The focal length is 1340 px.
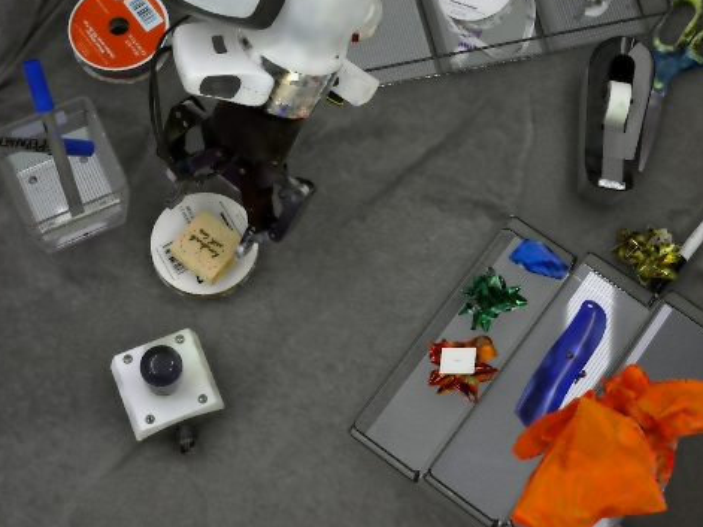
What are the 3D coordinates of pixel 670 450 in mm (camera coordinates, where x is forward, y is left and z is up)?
(1112, -262, -153)

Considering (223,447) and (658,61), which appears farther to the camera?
(658,61)

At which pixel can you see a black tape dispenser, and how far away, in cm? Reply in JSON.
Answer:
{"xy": [615, 153], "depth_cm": 125.7}

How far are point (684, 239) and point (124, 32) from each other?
58.6 cm

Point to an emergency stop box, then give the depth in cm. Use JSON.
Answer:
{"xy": [154, 405], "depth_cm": 115.7}

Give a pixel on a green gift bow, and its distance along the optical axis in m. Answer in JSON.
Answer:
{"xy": [484, 305], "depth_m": 1.222}

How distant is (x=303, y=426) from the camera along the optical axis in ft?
3.984

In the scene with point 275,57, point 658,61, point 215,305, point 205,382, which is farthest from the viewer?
point 658,61

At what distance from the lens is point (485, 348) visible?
120.2cm

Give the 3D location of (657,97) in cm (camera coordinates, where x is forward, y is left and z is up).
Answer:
(133.6, -30.3, 16.4)

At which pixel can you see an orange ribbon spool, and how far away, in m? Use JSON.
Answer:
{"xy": [105, 60], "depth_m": 1.294}

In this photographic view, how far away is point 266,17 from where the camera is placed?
99.9 centimetres

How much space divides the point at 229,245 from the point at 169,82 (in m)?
0.202

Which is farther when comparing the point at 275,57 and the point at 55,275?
the point at 55,275

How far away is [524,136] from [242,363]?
357mm

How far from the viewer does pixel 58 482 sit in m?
1.186

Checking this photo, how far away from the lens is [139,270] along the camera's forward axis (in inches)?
49.31

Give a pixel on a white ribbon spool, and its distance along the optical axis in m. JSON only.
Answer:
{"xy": [484, 15], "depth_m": 1.320}

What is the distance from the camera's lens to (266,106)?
41.71 inches

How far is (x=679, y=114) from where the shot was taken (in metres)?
1.339

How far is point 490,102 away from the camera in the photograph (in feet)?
4.370

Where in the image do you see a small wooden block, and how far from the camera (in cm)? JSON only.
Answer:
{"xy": [214, 244], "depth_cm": 122.0}

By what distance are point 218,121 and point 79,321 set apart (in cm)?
25.8
